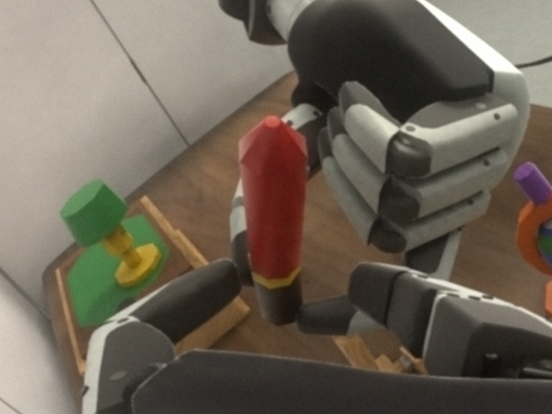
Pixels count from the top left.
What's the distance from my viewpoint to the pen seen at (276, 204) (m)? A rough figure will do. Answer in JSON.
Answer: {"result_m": 0.13}
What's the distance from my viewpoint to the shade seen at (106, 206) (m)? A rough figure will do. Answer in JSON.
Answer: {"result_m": 0.45}
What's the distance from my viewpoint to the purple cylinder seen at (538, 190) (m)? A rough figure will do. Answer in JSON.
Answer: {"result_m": 0.27}
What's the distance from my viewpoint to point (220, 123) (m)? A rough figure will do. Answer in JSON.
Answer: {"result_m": 0.92}
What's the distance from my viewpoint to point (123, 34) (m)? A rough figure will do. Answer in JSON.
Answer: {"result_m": 0.80}
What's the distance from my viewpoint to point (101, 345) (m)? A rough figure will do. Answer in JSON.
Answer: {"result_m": 0.12}
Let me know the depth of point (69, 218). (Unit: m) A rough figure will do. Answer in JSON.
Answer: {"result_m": 0.44}
